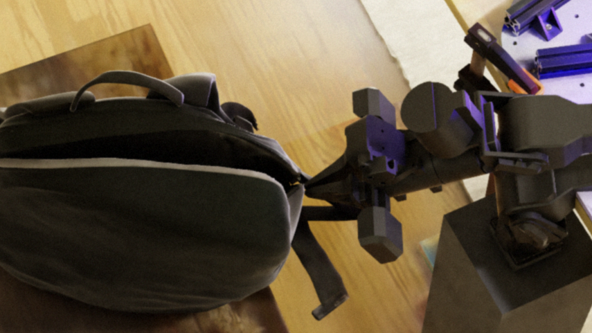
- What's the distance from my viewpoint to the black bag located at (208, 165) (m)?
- 1.50 m from the camera.
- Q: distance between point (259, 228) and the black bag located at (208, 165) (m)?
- The distance is about 0.13 m.
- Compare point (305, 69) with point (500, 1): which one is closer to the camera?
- Should be point (500, 1).
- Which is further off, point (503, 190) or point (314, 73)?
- Looks like point (314, 73).
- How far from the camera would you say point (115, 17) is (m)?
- Somewhere near 2.79 m.
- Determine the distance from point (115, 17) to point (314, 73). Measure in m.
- approx 0.39 m
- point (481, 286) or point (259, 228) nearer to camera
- Point (259, 228).
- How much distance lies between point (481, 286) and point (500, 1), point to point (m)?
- roughly 0.33 m
